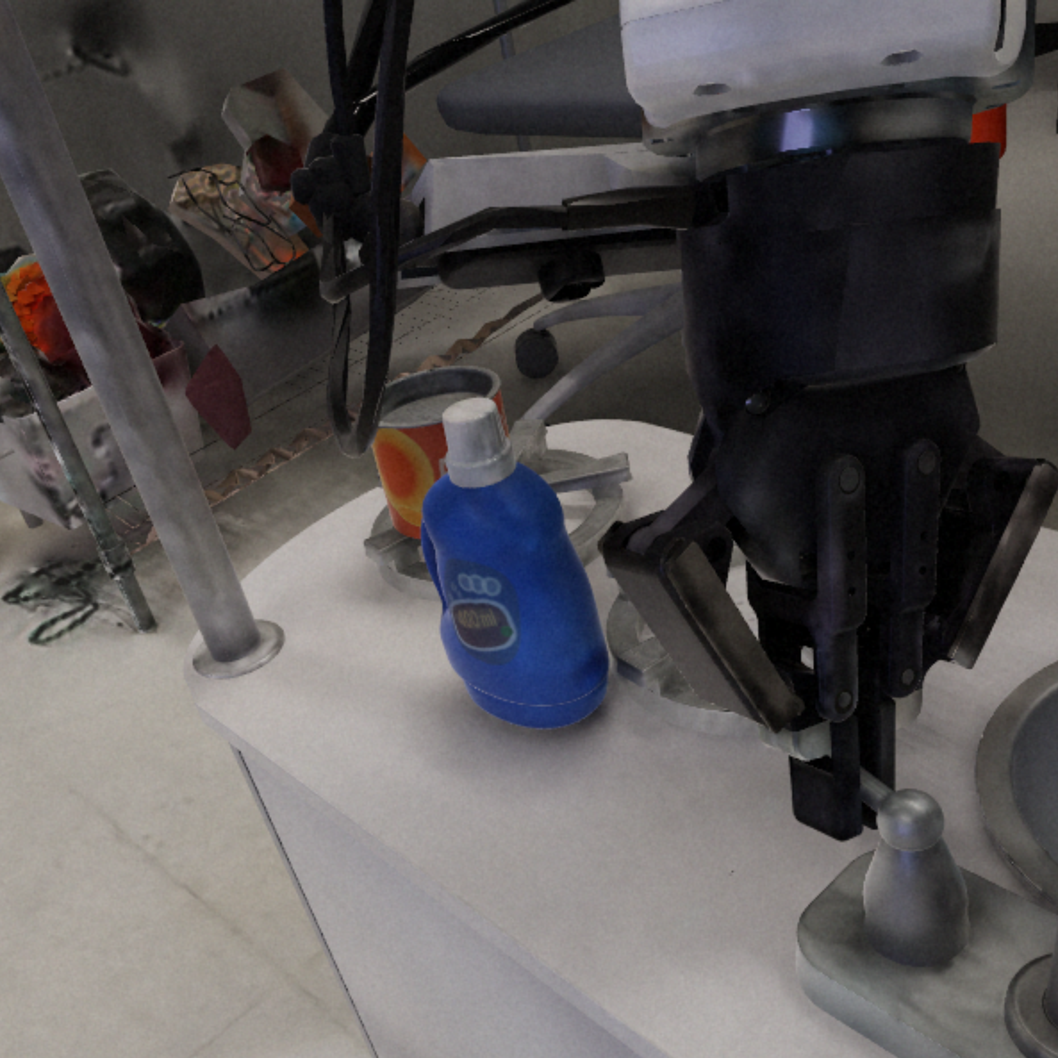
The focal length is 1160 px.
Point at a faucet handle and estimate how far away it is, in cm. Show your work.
Pixel: (898, 925)
Endpoints: (868, 866), (955, 864)
Apparent span = √((955 - 868)² + (866 - 864)²) = 87 px
Actual span ≈ 2.2 cm
Depth = focal length · actual span / apparent span = 1160 · 2.2 / 87 = 29.3 cm
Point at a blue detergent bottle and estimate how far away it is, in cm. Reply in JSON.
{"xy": [521, 545], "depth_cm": 40.5}
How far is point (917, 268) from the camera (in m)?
0.249
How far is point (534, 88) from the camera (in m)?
1.336
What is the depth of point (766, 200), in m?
0.251
